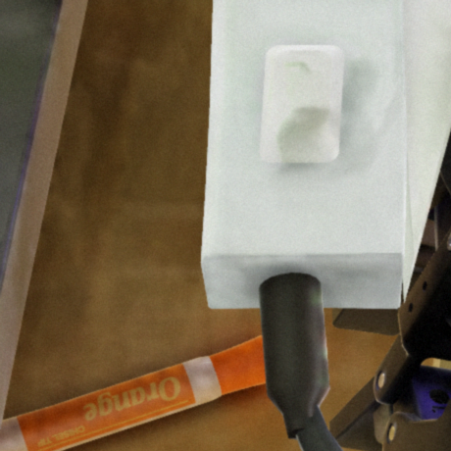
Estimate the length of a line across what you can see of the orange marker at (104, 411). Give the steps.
True size ≈ 1.6 cm
Edges: (97, 390), (111, 433)
Size in the image = √((111 - 97)² + (433 - 390)²) = 45 px
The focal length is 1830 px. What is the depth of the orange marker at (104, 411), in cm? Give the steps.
Distance = focal length × true size / size in the image = 1830 × 1.6 / 45 = 65.1 cm
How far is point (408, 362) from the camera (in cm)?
46.7
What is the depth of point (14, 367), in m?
0.69
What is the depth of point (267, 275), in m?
0.33
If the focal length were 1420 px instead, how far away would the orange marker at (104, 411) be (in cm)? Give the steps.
Distance = focal length × true size / size in the image = 1420 × 1.6 / 45 = 50.5 cm
